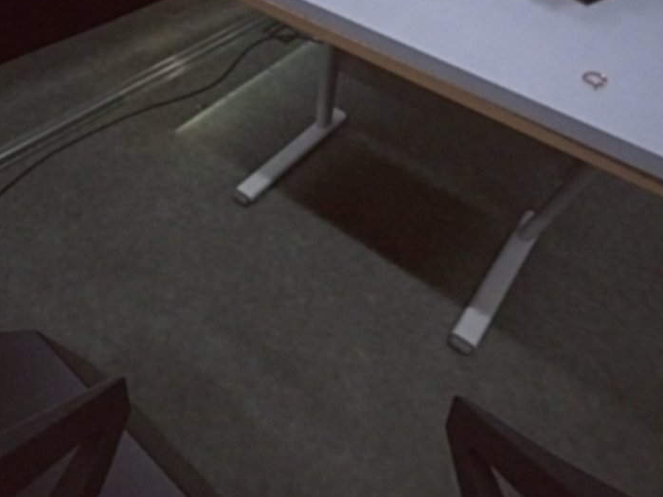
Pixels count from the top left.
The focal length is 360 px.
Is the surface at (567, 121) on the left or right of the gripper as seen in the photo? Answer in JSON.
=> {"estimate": "right"}
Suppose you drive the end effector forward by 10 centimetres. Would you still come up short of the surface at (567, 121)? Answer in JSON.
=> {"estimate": true}
